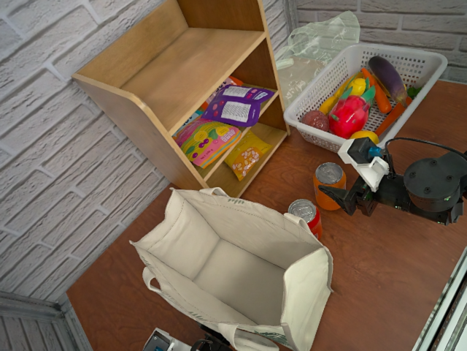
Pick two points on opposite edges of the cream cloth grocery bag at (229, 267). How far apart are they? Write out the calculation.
Physical size ~ 35.5 cm
Edges: (146, 234), (324, 306)
Size in the image = sqrt((324 - 146)**2 + (306 - 234)**2) = 192 px
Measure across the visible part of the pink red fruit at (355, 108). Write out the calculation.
Physical size ~ 8.8 cm
Edges: (339, 98), (368, 117)
Size in the image = sqrt((368 - 339)**2 + (117 - 98)**2) = 35 px
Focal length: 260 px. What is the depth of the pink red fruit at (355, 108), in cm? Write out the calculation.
Distance = focal length * physical size / size in the image = 260 * 8.8 / 35 = 65.4 cm
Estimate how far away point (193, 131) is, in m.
0.60
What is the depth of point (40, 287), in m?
0.69
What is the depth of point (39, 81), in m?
0.51
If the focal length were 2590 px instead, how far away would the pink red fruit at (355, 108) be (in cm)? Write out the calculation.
Distance = focal length * physical size / size in the image = 2590 * 8.8 / 35 = 651.2 cm
